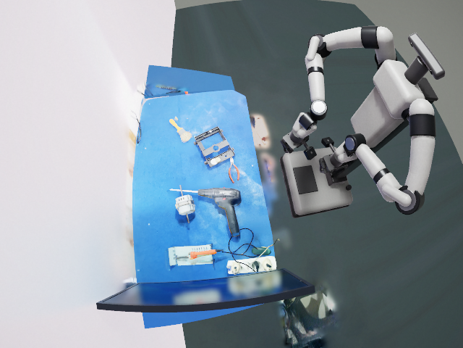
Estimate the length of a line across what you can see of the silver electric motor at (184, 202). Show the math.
Real size ≈ 7.9 cm
Edge pixels: (178, 210), (191, 196)
Size in pixels = sqrt((191 - 178)^2 + (210 - 196)^2) = 19 px
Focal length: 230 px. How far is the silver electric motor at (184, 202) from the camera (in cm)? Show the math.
Distance = focal length * real size / size in pixels = 230 * 7.9 / 19 = 95.6 cm
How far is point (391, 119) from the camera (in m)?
0.69
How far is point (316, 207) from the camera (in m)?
1.50
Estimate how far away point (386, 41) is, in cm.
55.4
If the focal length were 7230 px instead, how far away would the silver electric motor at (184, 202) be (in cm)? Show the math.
Distance = focal length * real size / size in pixels = 7230 * 7.9 / 19 = 3006.2 cm
